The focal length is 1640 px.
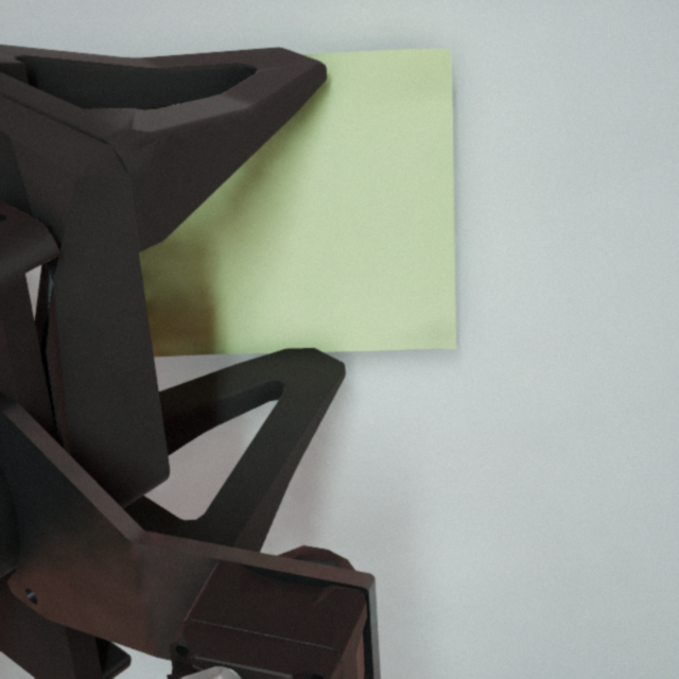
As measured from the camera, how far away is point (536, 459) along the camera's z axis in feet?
1.40

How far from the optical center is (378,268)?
0.37 m

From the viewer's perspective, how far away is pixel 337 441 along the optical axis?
424 millimetres

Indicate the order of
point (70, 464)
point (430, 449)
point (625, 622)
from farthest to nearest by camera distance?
point (625, 622) → point (430, 449) → point (70, 464)

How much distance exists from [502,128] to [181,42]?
7.5 centimetres

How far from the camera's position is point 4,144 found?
282 mm

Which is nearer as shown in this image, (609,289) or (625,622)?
(609,289)

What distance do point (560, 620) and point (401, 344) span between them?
0.12m

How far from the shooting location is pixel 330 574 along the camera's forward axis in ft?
0.82

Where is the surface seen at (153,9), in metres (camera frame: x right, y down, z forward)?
(-0.041, -0.072, 0.360)

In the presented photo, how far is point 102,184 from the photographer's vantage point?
0.27 meters

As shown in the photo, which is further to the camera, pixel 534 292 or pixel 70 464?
pixel 534 292

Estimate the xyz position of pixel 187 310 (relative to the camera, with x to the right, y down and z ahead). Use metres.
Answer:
(-0.035, -0.007, 0.380)

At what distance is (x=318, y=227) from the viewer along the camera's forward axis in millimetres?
367

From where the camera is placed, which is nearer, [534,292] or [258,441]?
[258,441]

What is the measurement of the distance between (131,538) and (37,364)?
0.03m

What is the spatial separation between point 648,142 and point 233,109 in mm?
115

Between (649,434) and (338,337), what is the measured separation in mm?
91

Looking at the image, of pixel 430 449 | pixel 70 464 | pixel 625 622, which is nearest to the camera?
pixel 70 464

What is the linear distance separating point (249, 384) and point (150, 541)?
4.67 inches

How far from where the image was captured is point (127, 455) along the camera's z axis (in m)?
0.29

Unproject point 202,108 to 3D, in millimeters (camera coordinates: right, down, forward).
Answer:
(-25, -42, 297)

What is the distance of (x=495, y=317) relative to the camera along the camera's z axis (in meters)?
0.40
